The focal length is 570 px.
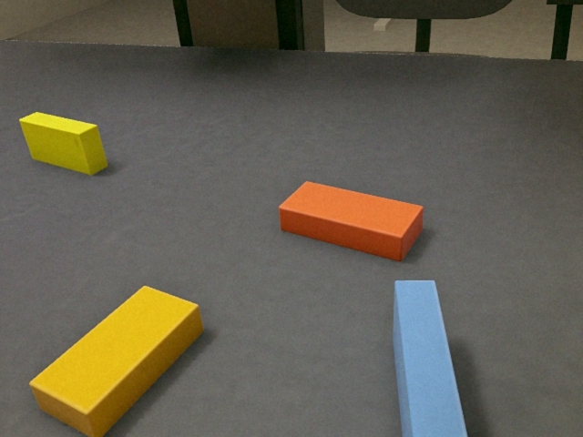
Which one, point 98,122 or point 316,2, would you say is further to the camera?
point 316,2

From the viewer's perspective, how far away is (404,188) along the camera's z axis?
0.31 metres

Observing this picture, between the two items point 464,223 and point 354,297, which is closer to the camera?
point 354,297

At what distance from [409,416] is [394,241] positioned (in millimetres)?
107

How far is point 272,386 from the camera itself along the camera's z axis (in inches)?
7.93

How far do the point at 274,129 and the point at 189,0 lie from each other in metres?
0.30

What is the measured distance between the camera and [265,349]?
21.7 cm

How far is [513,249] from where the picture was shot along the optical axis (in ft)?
0.85

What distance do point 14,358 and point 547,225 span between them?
241 millimetres

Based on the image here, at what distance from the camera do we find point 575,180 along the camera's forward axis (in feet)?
1.00

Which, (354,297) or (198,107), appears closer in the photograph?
(354,297)

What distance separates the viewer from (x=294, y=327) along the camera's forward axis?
0.23 meters

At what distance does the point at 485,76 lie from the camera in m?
0.45

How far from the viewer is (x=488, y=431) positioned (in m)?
0.18

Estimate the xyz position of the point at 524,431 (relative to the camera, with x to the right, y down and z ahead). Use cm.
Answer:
(7.3, 6.7, 17.9)

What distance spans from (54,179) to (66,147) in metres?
0.02

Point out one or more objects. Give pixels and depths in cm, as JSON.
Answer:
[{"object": "red-orange block", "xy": [304, 207], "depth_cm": 27.5}, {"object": "golden yellow block", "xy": [106, 393], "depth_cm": 18.6}, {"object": "blue block", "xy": [413, 336], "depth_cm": 17.8}]

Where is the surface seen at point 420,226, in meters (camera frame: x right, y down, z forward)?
(0.061, 0.004, 0.271)
